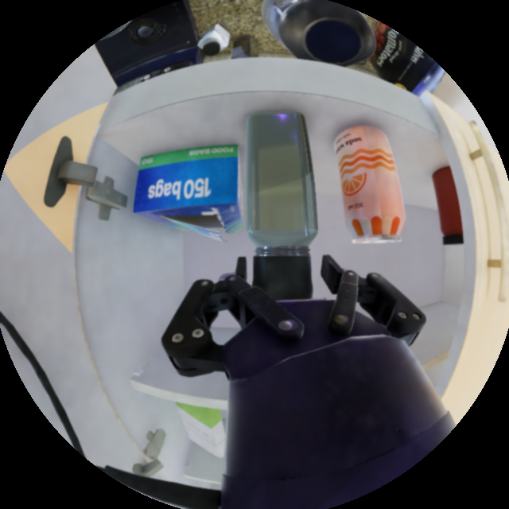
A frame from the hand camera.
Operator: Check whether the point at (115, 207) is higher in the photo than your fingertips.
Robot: Yes.
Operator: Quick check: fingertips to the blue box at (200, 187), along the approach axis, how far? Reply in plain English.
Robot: The gripper's remaining advance to be level with the blue box is 4.7 centimeters.
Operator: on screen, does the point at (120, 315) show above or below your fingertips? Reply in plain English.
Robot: In the camera image, the point at (120, 315) is below the fingertips.
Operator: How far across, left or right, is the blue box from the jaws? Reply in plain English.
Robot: Measured left/right from the fingertips, the blue box sits 9.0 centimeters left.
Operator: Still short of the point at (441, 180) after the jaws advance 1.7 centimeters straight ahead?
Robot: yes
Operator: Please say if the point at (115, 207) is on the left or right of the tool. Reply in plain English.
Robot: Aligning the TCP with the point at (115, 207) requires a shift to the left.
